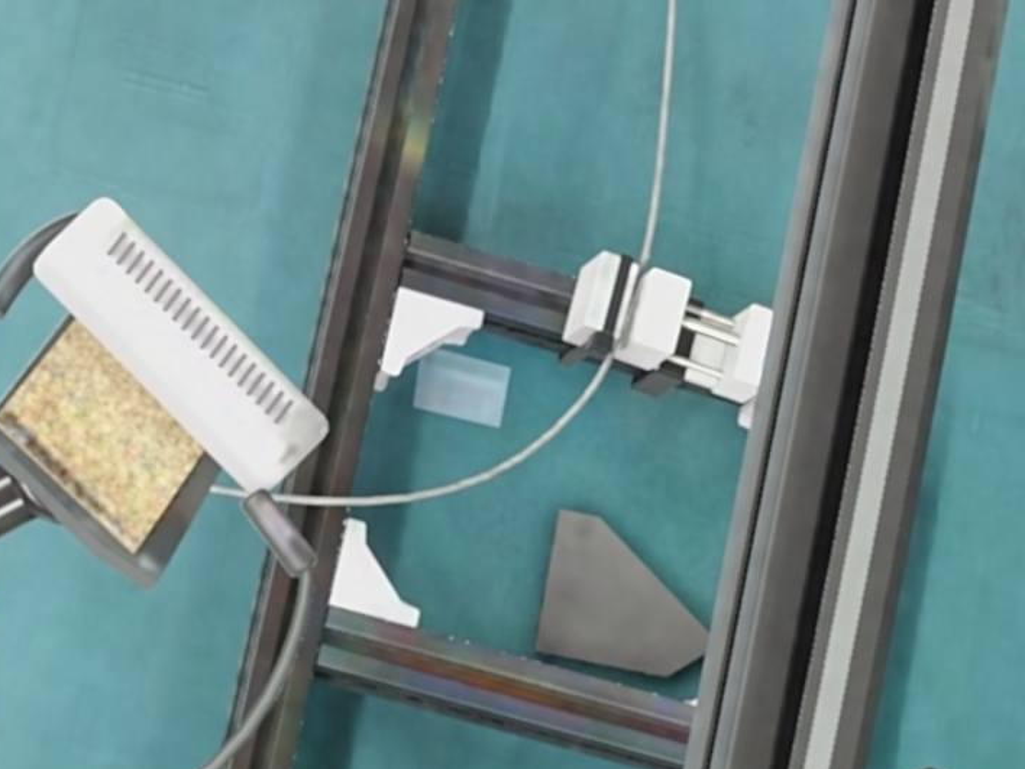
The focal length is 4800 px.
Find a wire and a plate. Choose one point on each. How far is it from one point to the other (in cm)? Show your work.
Wire: at (663, 132), depth ≈ 154.2 cm
Plate: at (597, 568), depth ≈ 154.2 cm
Offset in the image plane ≈ 14.2 cm
Depth offset = 154.2 − 154.2 = 0.0 cm
Distance = √(offset in the image plane² + depth offset²) = √(14.2² + 0.0²) = 14.2 cm
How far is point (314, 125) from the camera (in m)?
1.555
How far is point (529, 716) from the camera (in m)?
1.488
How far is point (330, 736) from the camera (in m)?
1.515
